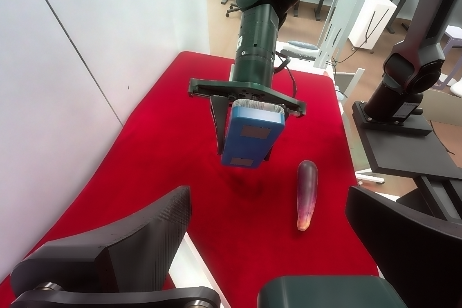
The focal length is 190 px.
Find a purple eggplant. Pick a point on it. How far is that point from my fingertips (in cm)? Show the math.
Where the fingertips would meet: pixel (269, 198), depth ≈ 12.4 cm
Purple eggplant: pixel (310, 169), depth ≈ 41.3 cm
Ahead = object depth - fingertip depth = 41.3 - 12.4 = 28.9 cm
Right of the fingertips ≈ 12.0 cm
Down from the fingertips ≈ 1.9 cm
Distance = √(ahead² + right² + down²) = √(28.9² + 12.0² + 1.9²) = 31.3 cm
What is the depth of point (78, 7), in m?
0.341
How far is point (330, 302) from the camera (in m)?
0.026
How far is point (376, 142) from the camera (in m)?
0.472
